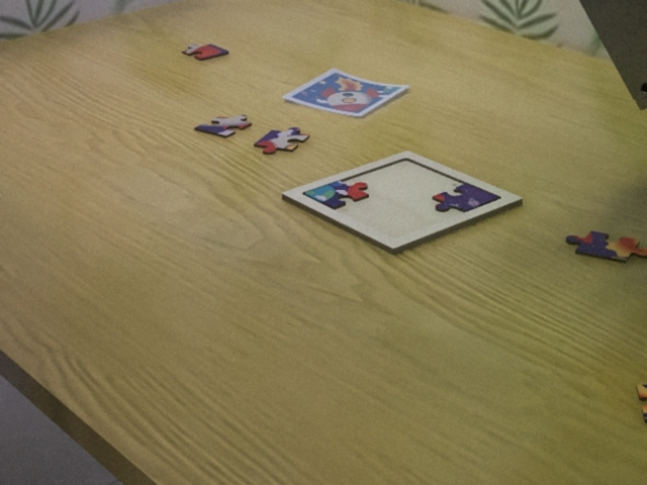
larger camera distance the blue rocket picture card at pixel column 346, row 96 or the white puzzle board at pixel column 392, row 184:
the blue rocket picture card
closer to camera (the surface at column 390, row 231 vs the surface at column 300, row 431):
the surface at column 300, row 431
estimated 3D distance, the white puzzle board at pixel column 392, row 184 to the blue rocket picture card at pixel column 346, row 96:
7 inches
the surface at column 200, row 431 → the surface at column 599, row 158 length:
16 inches
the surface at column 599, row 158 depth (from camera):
35 inches
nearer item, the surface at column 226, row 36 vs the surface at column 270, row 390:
the surface at column 270, row 390
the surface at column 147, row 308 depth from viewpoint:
28 inches
